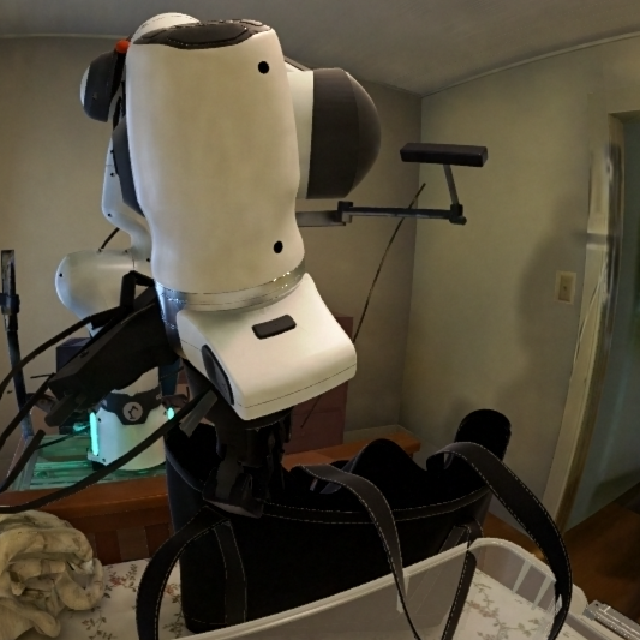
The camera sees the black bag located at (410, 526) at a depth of 34.3 centimeters.
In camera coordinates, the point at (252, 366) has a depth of 20.2 centimeters.
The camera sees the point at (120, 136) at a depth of 23.4 centimeters.
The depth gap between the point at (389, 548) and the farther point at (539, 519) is 4.4 centimeters.
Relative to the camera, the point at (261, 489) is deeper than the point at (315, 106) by 5.2 centimeters.
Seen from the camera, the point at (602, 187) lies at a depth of 164.3 centimeters.
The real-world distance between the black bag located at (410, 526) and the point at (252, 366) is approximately 23.0 centimeters.
